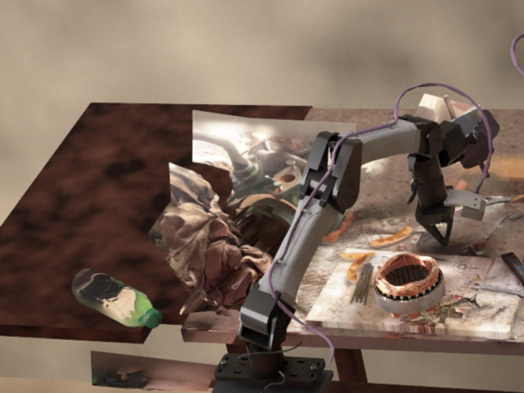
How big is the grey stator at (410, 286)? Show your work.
True size ~ 13.5 cm
Edges: (373, 286), (445, 286)
Apparent size = 445 - 373 = 72 px
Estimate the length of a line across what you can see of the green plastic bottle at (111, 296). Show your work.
True size ~ 7.1 cm
Edges: (103, 313), (119, 281)
Apparent size = sqrt((119 - 103)**2 + (313 - 281)**2) = 36 px
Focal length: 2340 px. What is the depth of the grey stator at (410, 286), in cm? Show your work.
Distance = focal length * true size / apparent size = 2340 * 13.5 / 72 = 438.8 cm
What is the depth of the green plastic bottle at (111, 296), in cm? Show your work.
Distance = focal length * true size / apparent size = 2340 * 7.1 / 36 = 461.5 cm
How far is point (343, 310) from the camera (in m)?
4.432
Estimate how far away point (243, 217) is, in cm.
453.1
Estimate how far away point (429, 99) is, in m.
4.843
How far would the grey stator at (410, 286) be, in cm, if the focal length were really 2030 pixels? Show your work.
Distance = focal length * true size / apparent size = 2030 * 13.5 / 72 = 380.6 cm
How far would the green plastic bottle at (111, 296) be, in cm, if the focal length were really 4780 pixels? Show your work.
Distance = focal length * true size / apparent size = 4780 * 7.1 / 36 = 942.7 cm
